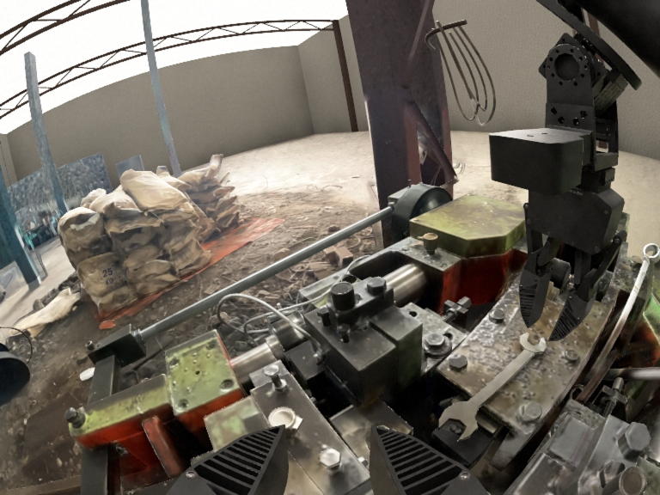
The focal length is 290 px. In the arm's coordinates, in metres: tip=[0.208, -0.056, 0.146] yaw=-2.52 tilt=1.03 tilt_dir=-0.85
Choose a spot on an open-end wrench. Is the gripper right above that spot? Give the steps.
Open-end wrench: pixel (465, 413)
Where the gripper would land: below the image
Error right in the image ≈ 0.105 m
Error up in the image ≈ 0.078 m
Image right, in the arm's axes = (cos(yaw), sin(yaw)) = (cos(-2.52), sin(-2.52)) = (-0.813, -0.582)
Image up, in the arm's axes = (-sin(yaw), cos(yaw)) = (0.582, -0.813)
Move = error right × image right + error up × image up = 0.105 × (-0.813, -0.582) + 0.078 × (0.582, -0.813) = (-0.040, -0.125) m
Goal = tip + move = (0.208, -0.056) + (-0.040, -0.125) = (0.168, -0.181) m
Length of the move = √((-0.040)² + (-0.125)²) = 0.131 m
Lined up (within 0.02 m)? 0.131 ≥ 0.02, so no
